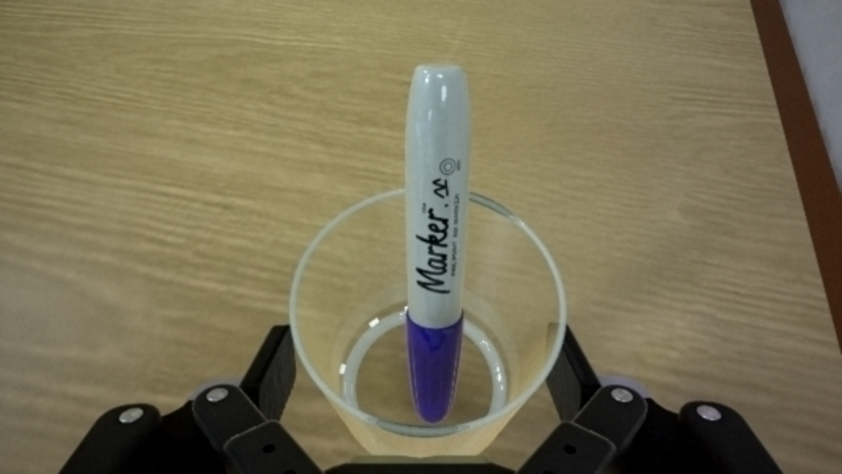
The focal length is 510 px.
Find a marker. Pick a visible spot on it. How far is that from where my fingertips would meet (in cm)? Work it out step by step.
Where the fingertips would meet: at (420, 328), depth ≈ 18.4 cm
Marker: at (428, 190), depth ≈ 15.1 cm
Ahead = object depth - fingertip depth = 15.1 - 18.4 = -3.3 cm
Right of the fingertips ≈ 0.2 cm
Down from the fingertips ≈ -4.7 cm
Distance = sqrt(ahead^2 + right^2 + down^2) = sqrt((-3.3)^2 + 0.2^2 + (-4.7)^2) = 5.7 cm
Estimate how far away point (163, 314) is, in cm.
24.5
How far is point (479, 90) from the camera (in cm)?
33.8
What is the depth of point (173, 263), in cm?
26.2
